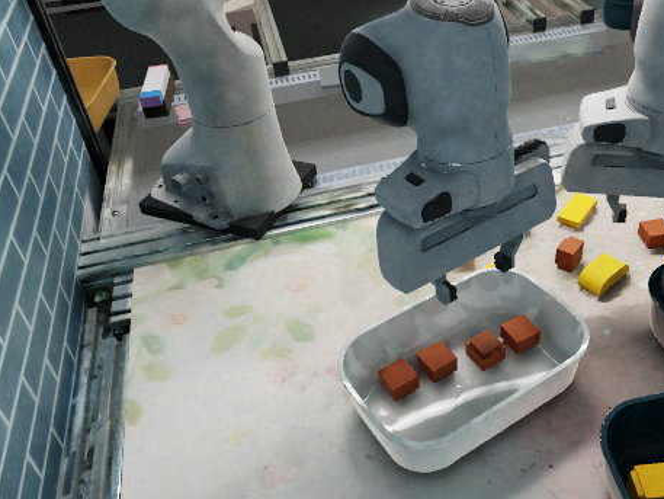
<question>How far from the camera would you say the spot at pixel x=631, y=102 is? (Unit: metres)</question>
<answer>0.638</answer>
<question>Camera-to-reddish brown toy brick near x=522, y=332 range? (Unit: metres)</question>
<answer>0.727</answer>
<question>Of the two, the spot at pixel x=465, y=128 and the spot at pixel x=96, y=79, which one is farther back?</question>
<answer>spot at pixel x=96, y=79</answer>
